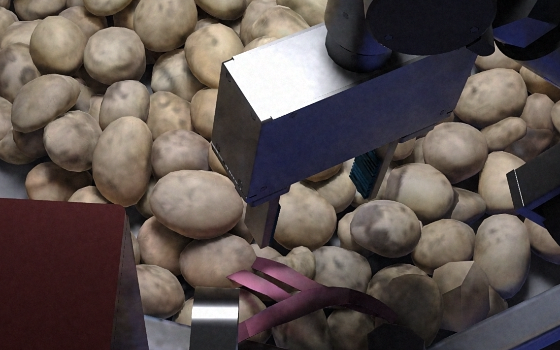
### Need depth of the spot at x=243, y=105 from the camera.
~64.7 centimetres

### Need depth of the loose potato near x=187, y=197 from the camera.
~86.3 centimetres

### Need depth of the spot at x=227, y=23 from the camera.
~98.5 centimetres

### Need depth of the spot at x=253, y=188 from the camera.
~69.1 centimetres

